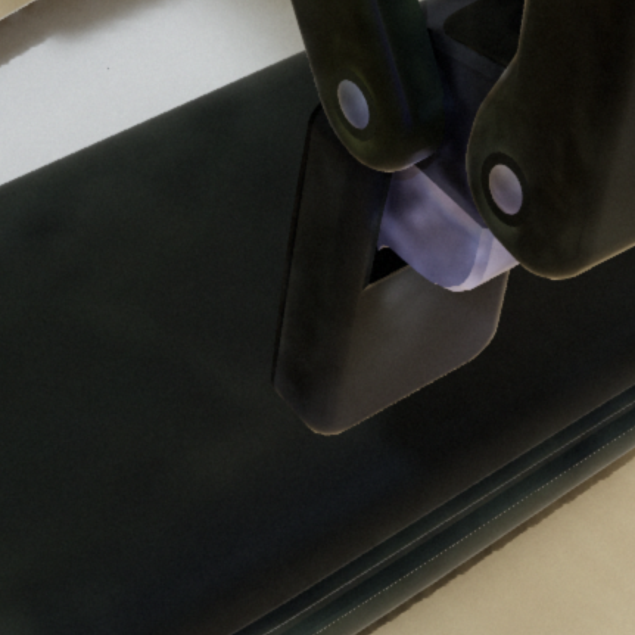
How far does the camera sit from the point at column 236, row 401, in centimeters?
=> 40.5 cm
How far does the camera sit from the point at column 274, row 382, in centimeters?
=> 33.0 cm
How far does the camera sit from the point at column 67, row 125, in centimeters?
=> 48.5 cm
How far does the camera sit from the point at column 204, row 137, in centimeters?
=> 43.4 cm
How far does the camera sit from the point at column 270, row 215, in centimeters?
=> 42.5 cm
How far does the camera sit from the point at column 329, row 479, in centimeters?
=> 40.2 cm
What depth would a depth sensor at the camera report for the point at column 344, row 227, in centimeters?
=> 30.9 cm
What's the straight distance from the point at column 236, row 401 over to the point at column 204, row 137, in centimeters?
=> 4.2 cm
